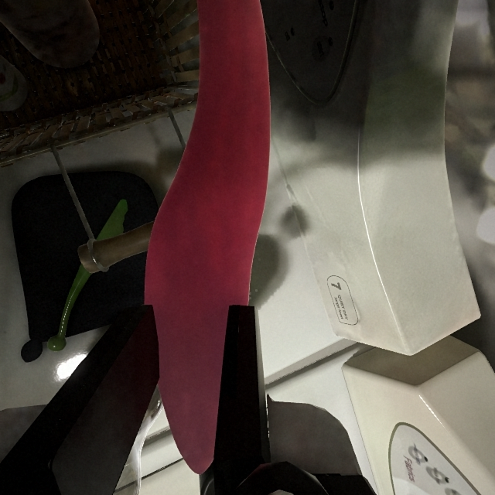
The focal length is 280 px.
Relative to my fingertips, how far to the side is the green utensil at [53, 341]? [centimetres] Just the number. Use signs: + is right.
Answer: -16.9
how far ahead along the gripper direction is the basket at [88, 255]
[centimetres] Just the number.
Answer: 9.8
Are you pointing at the basket at [88, 255] closely enough that the miss is under 4.7 cm? Write 1 for yes and 0 for no.
Answer: 0
How far does the hand need to go straight ahead to be even with the green utensil at [53, 341]? [centimetres] Just the number.
Answer: 15.8
